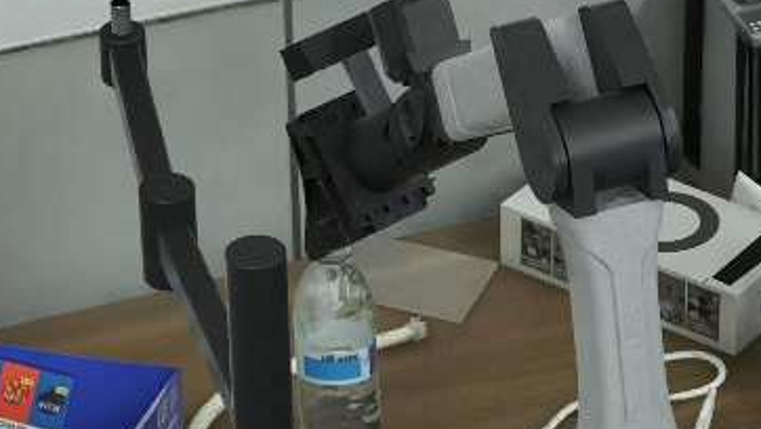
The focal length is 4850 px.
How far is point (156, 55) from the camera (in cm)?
385.9
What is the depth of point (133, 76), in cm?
282.9
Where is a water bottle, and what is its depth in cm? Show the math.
Location: (328, 303)
Edge pixels: (296, 375), (376, 370)
Size in the image = sqrt((376 - 296)^2 + (375 - 370)^2) = 80 px
True size ≈ 5.9 cm
Distance from the camera = focal length * true size / size in the image = 4850 * 5.9 / 80 = 357.7 cm
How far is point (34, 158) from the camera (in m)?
3.868
